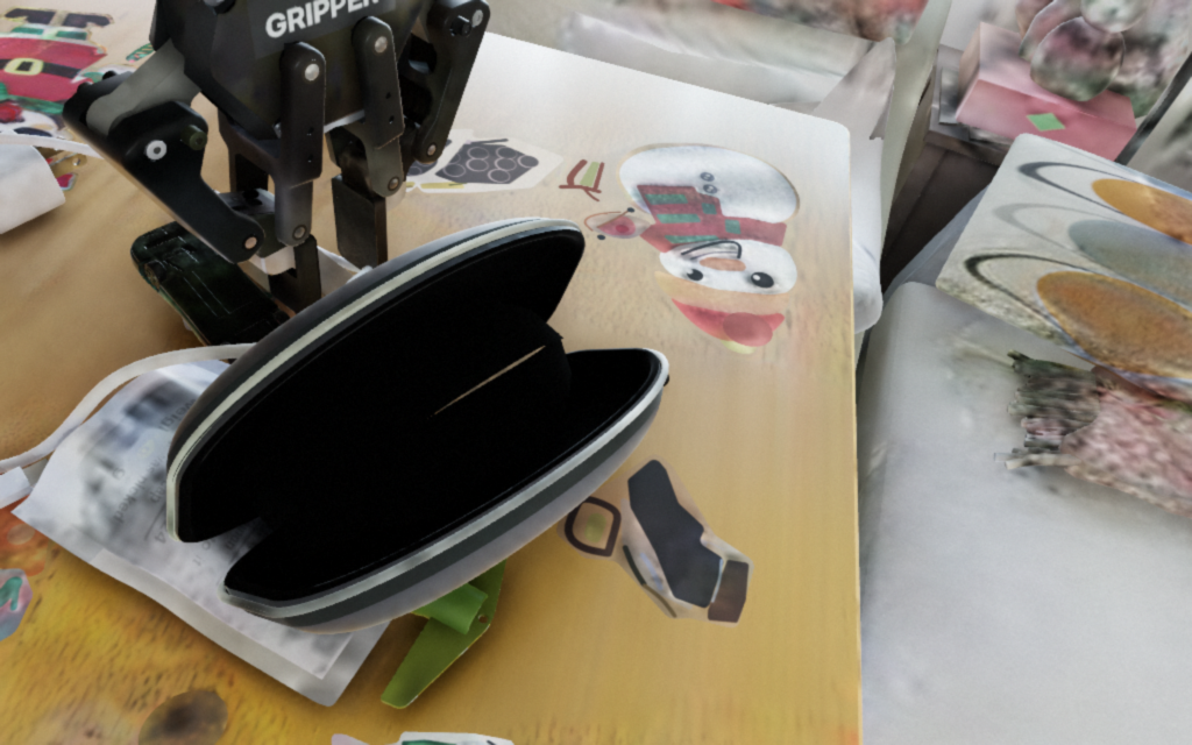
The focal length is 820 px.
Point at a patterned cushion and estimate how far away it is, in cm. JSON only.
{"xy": [1078, 236], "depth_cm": 109.9}
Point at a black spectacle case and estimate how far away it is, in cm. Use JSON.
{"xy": [335, 413], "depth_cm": 23.1}
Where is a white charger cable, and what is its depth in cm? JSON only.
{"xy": [21, 479], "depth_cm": 23.4}
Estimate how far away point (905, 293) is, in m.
1.357
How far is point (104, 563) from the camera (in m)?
0.228
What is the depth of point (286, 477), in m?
0.218
